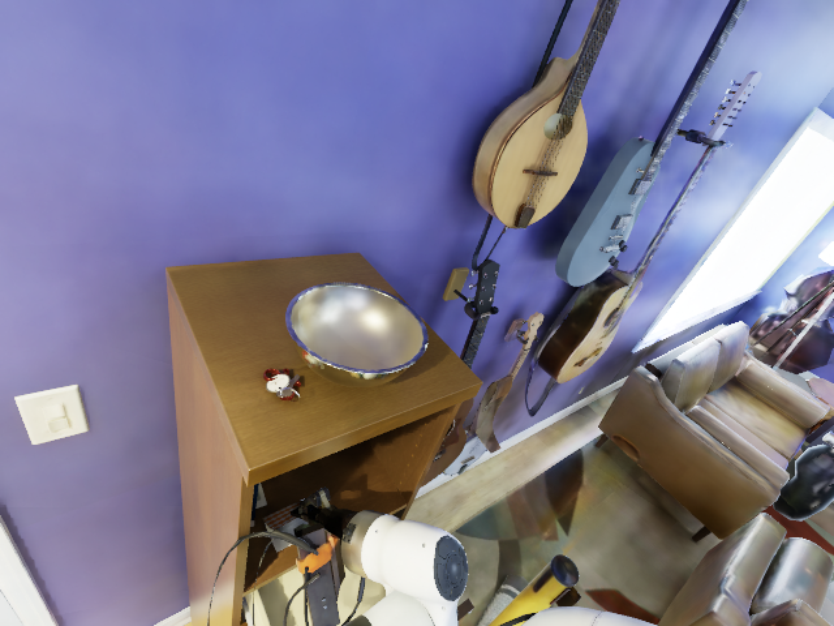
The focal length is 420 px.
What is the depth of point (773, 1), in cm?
127.7
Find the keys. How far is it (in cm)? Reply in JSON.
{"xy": [275, 385], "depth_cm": 53.8}
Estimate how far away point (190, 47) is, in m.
0.539
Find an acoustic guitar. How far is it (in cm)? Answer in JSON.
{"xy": [471, 351], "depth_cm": 117.5}
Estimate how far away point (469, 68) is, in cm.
79.7
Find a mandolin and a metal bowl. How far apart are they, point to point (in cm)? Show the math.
Mandolin: at (545, 138), depth ~ 86.5 cm
Metal bowl: at (347, 337), depth ~ 65.6 cm
Gap in the image plane ~ 55.0 cm
Depth gap = 86.5 - 65.6 = 20.9 cm
Total distance = sqrt(gap in the image plane**2 + depth gap**2) = sqrt(55.0**2 + 20.9**2) = 58.8 cm
